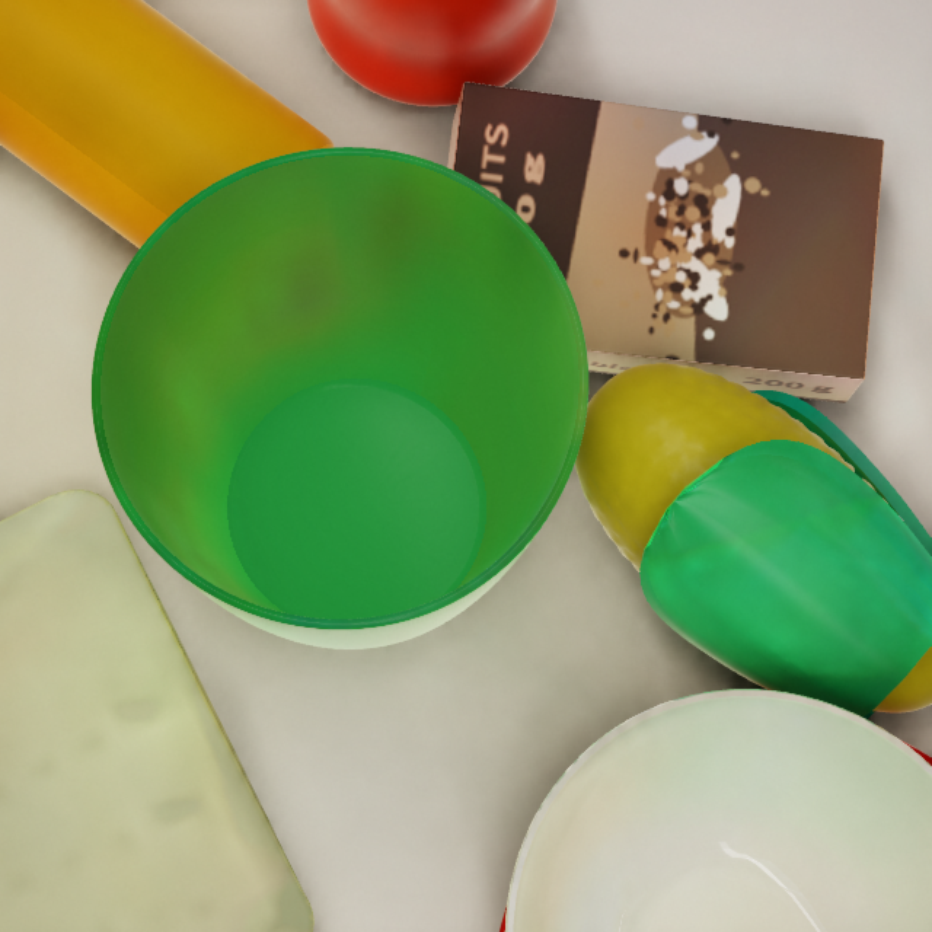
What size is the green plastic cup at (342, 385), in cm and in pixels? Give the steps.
Physical size ≈ 8.2 cm
Edges: (192, 585), (488, 191)
Apparent size = √((488 - 192)² + (585 - 191)²) = 493 px
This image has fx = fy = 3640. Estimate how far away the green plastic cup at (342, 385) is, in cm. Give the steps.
Distance = focal length · physical size / apparent size = 3640 · 8.2 / 493 = 60.5 cm
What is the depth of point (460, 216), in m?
0.58
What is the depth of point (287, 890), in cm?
61.9
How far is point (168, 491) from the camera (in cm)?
60.3
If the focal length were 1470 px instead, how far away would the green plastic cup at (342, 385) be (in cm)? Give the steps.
Distance = focal length · physical size / apparent size = 1470 · 8.2 / 493 = 24.5 cm
